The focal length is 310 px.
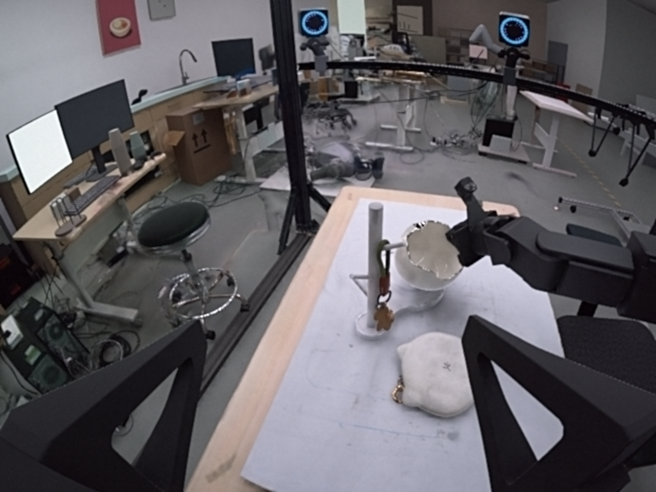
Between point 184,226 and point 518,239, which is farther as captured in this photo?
point 184,226

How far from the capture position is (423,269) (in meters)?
0.50

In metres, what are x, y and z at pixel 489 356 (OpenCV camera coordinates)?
(0.053, 0.036, 0.088)

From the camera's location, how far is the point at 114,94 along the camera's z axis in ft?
4.35

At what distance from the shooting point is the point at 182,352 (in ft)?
0.29

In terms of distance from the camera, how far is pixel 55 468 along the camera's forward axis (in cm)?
3.1

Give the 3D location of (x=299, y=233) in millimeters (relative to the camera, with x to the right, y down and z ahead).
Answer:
(-170, -74, 1843)

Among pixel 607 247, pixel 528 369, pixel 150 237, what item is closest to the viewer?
pixel 528 369

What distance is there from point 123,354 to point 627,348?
6.511 feet

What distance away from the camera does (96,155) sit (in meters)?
1.35

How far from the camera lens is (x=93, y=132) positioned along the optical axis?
4.166ft

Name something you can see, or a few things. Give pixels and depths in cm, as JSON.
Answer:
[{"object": "white plush pouch", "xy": [431, 377], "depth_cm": 42.6}, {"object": "green loop keychain", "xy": [385, 317], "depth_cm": 50.5}, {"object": "white peg stand", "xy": [366, 329], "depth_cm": 53.5}]

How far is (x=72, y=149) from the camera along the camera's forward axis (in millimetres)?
1168

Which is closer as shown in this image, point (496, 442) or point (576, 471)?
point (576, 471)

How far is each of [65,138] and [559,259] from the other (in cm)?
189.1

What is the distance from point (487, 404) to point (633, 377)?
963mm

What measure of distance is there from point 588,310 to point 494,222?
71.5 centimetres

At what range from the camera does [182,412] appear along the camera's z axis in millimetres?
85
